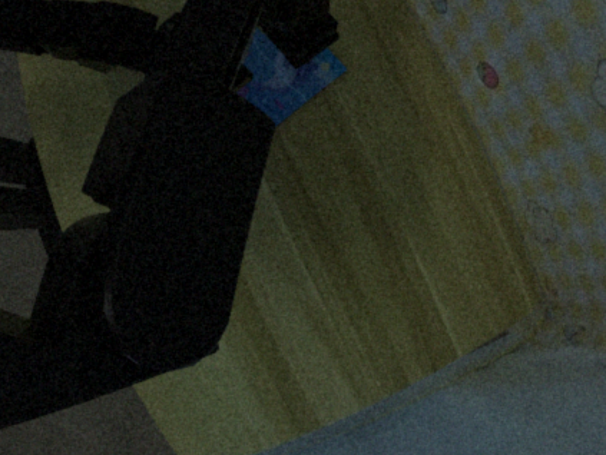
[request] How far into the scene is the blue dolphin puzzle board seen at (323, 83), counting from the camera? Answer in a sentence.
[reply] The distance between the lens and the blue dolphin puzzle board seen at (323, 83) is 51.7 cm.
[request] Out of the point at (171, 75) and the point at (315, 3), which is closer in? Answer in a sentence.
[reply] The point at (171, 75) and the point at (315, 3) differ in depth, and the closer of them is the point at (171, 75).
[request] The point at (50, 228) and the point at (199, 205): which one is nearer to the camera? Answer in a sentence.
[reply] Measured from the camera, the closer of the point at (50, 228) and the point at (199, 205) is the point at (199, 205).
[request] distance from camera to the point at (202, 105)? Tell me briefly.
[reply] The scene depth at the point at (202, 105) is 21.4 cm.
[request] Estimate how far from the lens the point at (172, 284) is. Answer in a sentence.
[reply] In this image, the depth of the point at (172, 284) is roughly 19.9 cm.
